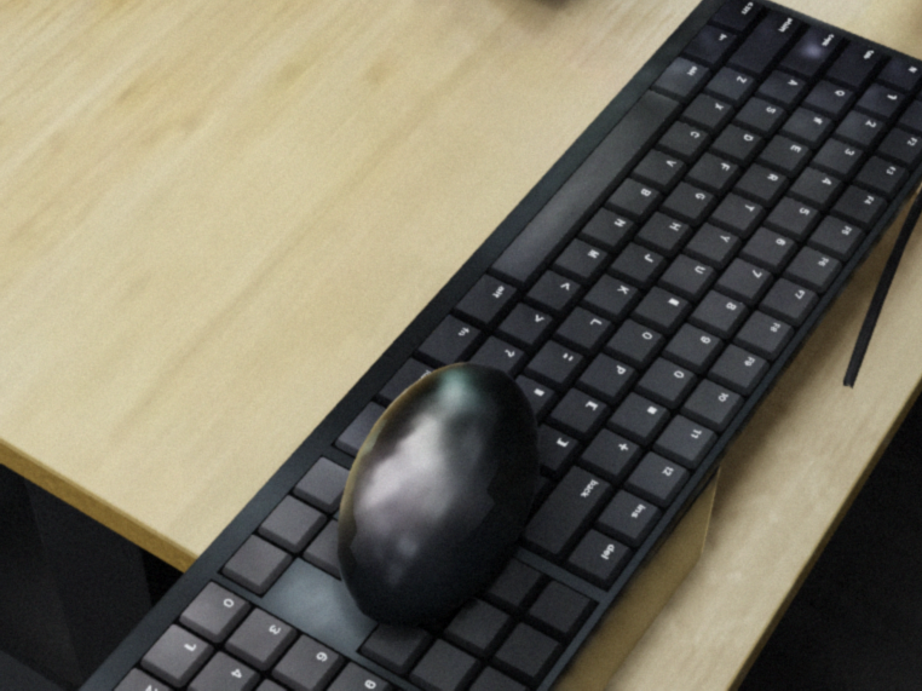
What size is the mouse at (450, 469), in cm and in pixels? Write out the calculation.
True size ≈ 9.7 cm
Edges: (375, 620), (500, 369)
Apparent size = √((500 - 375)² + (620 - 369)²) = 280 px
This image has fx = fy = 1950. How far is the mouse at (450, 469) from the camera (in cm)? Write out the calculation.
Distance = focal length · true size / apparent size = 1950 · 9.7 / 280 = 67.6 cm
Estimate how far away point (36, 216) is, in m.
0.818
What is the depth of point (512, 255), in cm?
73.8
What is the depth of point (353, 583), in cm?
62.4
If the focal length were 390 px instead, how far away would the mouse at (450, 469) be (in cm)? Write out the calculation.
Distance = focal length · true size / apparent size = 390 · 9.7 / 280 = 13.5 cm
